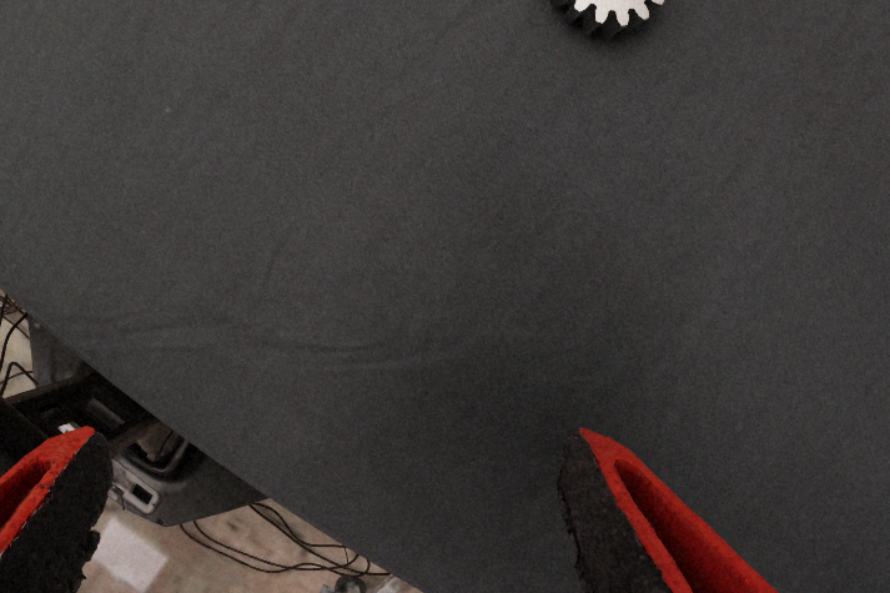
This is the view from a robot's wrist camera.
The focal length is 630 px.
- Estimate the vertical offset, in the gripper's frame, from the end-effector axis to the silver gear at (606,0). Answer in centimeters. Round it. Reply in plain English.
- The TCP, moving up or down in the tool frame to center on the silver gear at (606,0), needs to go 8 centimetres up.
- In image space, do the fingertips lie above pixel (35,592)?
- Yes.
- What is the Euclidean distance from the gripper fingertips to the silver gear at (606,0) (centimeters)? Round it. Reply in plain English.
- The silver gear at (606,0) lies roughly 17 centimetres from the fingertips.
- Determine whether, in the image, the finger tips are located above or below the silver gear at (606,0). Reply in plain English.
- In the image, the finger tips are below the silver gear at (606,0).
